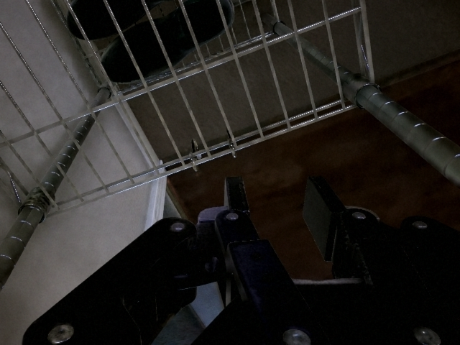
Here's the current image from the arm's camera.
Q: Based on the hand-eye camera, up or down to aim at the spot at pixel x=7, y=259?
A: Down.
Q: To grab the metal hook @ x=192, y=139, do I steer left or right?
A: Left.
Q: Lateral offset direction of the spot at pixel x=7, y=259 relative to the TCP: left or right?
A: Left.
